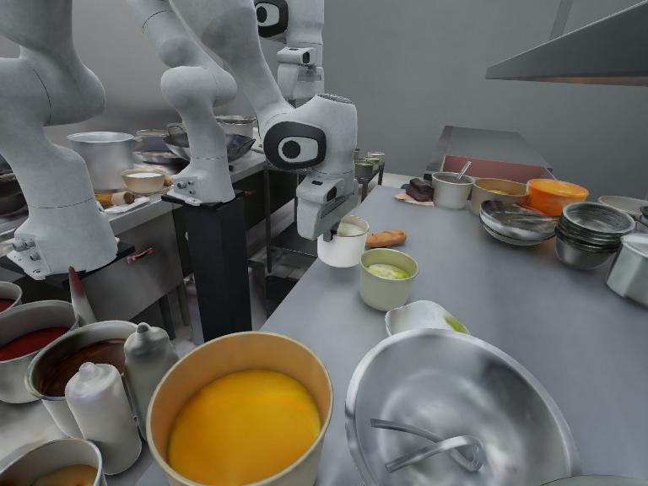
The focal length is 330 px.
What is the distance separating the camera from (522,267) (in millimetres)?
926

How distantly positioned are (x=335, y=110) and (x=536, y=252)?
2.638 ft

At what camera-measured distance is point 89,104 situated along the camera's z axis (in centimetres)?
63.5

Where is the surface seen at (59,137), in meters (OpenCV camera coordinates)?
(-1.488, -0.596, 1.877)

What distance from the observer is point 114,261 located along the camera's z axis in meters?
0.748

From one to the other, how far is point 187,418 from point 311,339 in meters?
0.258

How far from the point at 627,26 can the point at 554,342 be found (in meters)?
0.636

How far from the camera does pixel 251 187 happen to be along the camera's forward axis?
80.51 inches

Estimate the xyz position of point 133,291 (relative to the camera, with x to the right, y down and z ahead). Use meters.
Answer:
(-0.774, 0.197, 1.358)

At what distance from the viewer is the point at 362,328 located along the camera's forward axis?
0.661m

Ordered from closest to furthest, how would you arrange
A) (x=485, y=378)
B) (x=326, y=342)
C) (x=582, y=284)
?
1. (x=485, y=378)
2. (x=326, y=342)
3. (x=582, y=284)

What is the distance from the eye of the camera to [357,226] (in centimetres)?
83.5

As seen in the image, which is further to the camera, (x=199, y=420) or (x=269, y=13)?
(x=269, y=13)

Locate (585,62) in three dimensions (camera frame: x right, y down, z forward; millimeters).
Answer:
(195, -134, 249)

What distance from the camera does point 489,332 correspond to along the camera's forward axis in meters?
0.677

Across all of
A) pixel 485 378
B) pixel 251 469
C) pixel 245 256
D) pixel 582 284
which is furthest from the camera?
pixel 245 256

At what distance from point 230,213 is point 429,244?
0.648 metres

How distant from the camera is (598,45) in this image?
23.0 centimetres

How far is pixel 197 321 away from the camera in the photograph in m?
1.640

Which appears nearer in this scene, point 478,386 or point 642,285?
point 478,386

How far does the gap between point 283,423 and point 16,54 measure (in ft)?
7.233

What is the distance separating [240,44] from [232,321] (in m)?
0.990

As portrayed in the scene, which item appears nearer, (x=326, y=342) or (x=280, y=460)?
(x=280, y=460)
